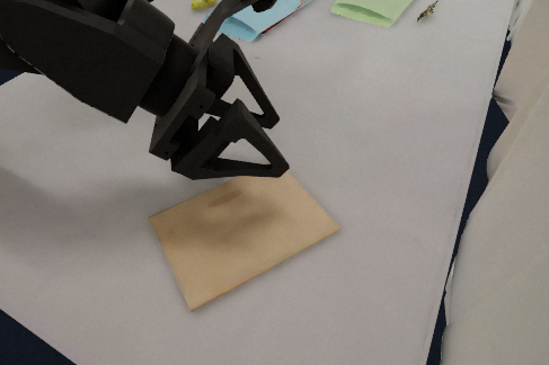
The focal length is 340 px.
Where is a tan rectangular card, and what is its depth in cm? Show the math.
Position in the image: (202, 247)
Edge pixels: (169, 264), (309, 194)
Size in pixels = √((309 - 169)² + (264 - 194)²) = 157 px
Physical size ≈ 14.1 cm
Distance from the camera = focal length · physical size / size in pixels = 340 · 14.1 / 157 = 30.5 cm
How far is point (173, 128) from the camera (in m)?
0.22
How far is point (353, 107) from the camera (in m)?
0.41
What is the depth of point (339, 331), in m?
0.24
